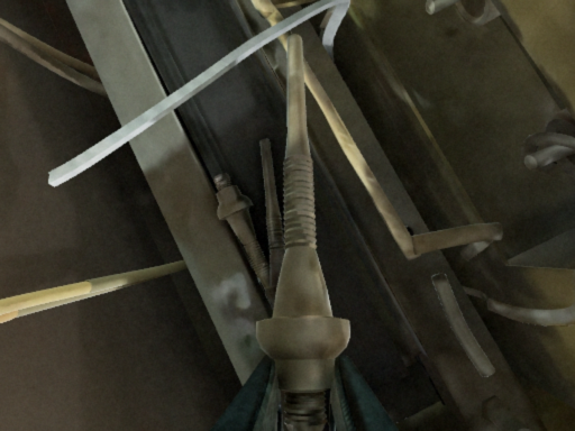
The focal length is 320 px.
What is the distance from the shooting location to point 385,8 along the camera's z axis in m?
0.25

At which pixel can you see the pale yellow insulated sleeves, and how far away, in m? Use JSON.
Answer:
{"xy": [103, 284], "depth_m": 0.180}

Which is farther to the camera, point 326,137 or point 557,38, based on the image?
point 326,137

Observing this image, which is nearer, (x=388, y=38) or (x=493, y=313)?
(x=388, y=38)

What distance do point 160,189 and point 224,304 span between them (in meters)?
0.10

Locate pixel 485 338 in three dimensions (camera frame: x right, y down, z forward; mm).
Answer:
(127, 79, 206)

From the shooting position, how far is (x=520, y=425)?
0.17m

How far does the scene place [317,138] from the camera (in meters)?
0.23

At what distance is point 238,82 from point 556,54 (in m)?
0.18

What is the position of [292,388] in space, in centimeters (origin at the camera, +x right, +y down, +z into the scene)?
(0.1, 4.4, 8.2)

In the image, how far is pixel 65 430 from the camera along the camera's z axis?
0.501ft

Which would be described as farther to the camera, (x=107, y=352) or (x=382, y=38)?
(x=382, y=38)

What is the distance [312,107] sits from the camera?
23.4cm

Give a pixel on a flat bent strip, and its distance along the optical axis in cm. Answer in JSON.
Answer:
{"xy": [239, 53], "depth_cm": 17.3}

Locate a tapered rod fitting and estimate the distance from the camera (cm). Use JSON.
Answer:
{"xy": [294, 338], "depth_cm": 8.2}

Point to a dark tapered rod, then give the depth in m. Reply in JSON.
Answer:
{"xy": [275, 229], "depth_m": 0.208}

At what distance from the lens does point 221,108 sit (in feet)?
0.76

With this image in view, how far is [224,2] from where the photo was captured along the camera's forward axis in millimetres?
261

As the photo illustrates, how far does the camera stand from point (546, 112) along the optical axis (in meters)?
0.23

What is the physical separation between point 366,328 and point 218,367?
0.20 metres
